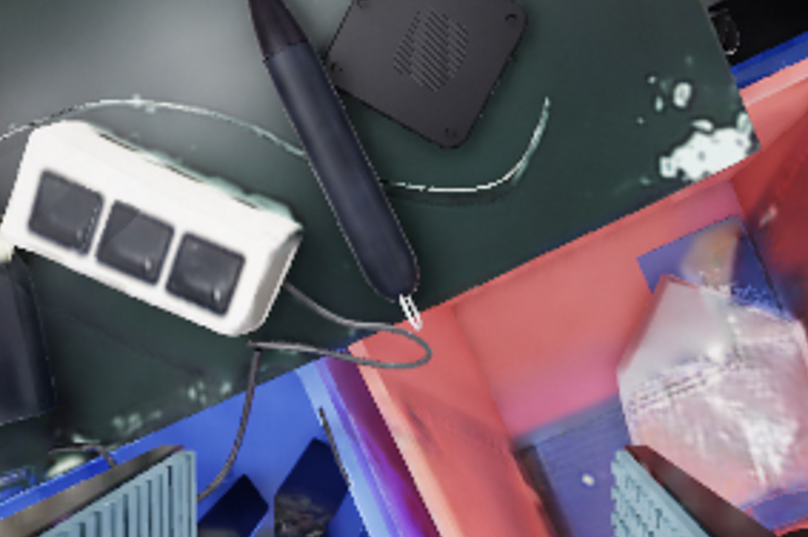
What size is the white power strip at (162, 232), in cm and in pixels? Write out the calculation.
Physical span: about 17.3 cm
Edge pixels: (20, 170), (279, 284)
Apparent span = sqrt((279 - 20)^2 + (284 - 170)^2) = 283 px
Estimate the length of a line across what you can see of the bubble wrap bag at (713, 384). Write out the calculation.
Physical span: about 30.8 cm
Edge pixels: (671, 274), (758, 502)
Apparent span = sqrt((758 - 671)^2 + (502 - 274)^2) = 244 px
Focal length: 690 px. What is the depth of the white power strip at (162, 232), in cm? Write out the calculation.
Distance = focal length * physical span / apparent span = 690 * 17.3 / 283 = 42.2 cm
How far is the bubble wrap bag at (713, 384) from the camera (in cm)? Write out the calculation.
Distance = focal length * physical span / apparent span = 690 * 30.8 / 244 = 87.1 cm
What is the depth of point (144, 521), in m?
0.12
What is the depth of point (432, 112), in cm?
44.1
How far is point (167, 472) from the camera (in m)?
0.13
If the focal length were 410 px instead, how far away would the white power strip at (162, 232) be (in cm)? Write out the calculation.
Distance = focal length * physical span / apparent span = 410 * 17.3 / 283 = 25.1 cm
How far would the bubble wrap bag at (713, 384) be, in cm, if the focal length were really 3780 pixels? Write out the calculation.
Distance = focal length * physical span / apparent span = 3780 * 30.8 / 244 = 477.1 cm
